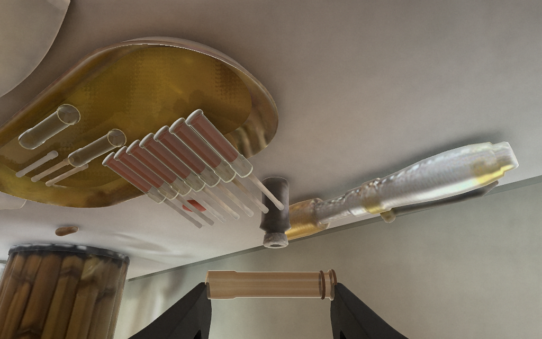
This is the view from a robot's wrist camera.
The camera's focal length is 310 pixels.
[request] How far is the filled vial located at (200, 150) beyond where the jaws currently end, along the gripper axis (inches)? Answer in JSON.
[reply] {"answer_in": 2.7}
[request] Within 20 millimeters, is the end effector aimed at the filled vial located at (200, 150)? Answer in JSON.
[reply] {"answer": false}
